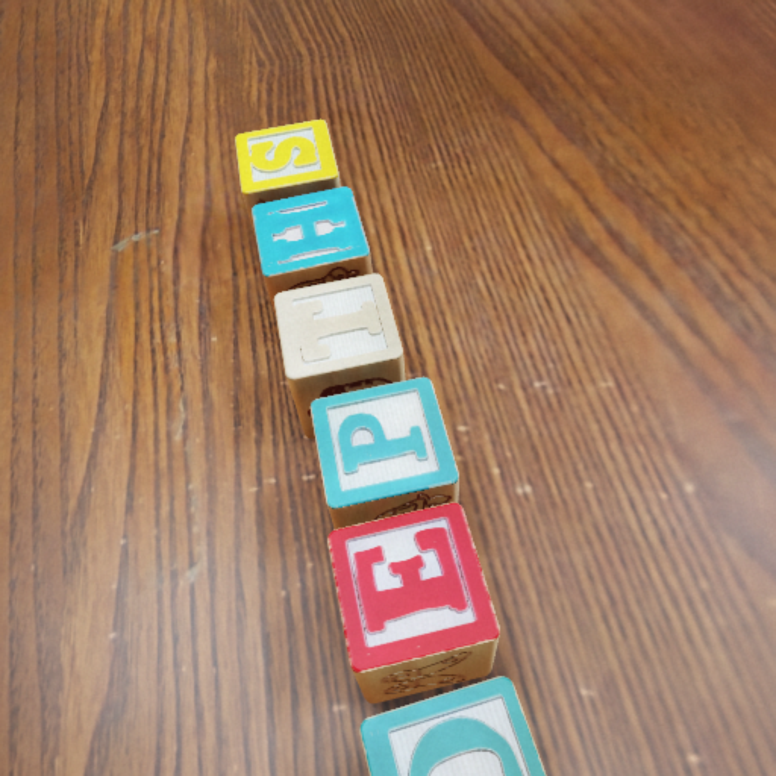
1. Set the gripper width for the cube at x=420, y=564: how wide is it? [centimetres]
roughly 3.0 cm
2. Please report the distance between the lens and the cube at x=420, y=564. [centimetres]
roughly 14.7 cm
